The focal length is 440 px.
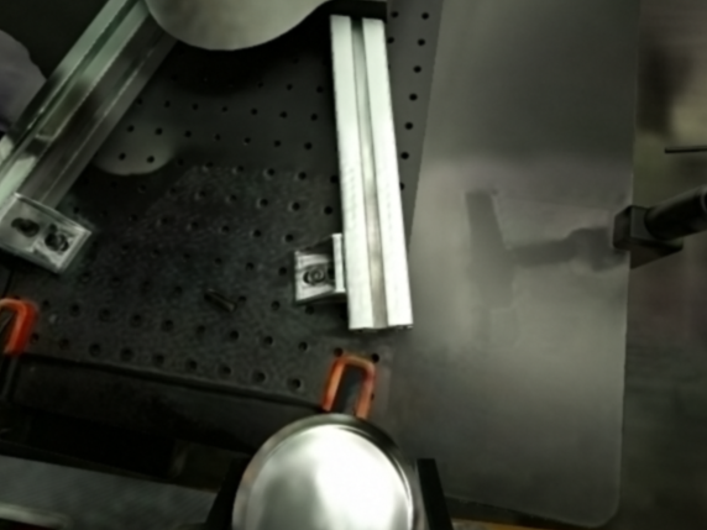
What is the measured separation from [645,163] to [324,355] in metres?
1.13

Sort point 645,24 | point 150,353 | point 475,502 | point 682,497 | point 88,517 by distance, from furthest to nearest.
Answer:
point 645,24 > point 682,497 > point 150,353 > point 475,502 > point 88,517

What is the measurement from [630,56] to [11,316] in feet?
1.68

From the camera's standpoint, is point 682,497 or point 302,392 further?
point 682,497

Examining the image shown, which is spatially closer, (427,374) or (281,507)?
(281,507)

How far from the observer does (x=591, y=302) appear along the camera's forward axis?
308 mm

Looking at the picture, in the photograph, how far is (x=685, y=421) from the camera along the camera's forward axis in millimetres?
965

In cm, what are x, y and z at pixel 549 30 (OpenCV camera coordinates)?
(16.2, -19.4, 36.1)

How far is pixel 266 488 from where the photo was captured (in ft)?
0.40

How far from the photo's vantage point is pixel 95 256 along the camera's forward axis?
34.5cm

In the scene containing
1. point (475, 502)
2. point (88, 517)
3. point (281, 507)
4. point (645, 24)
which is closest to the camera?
point (281, 507)

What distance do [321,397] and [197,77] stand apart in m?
0.28

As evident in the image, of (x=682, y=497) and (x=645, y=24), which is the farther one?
(x=645, y=24)

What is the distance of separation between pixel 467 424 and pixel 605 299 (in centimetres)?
12.9

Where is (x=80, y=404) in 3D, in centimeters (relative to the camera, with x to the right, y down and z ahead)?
(-20.2, 10.4, 33.2)

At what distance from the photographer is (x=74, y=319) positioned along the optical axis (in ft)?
1.10

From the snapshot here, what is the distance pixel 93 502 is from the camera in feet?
0.89

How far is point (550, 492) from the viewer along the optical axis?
0.28 metres

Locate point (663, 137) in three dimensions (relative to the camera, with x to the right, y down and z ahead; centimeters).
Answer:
(77.7, -31.9, 109.8)

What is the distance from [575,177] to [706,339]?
0.94m

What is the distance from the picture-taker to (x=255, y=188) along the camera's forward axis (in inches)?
13.52

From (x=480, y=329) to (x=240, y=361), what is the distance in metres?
0.17

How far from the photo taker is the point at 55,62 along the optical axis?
409 mm
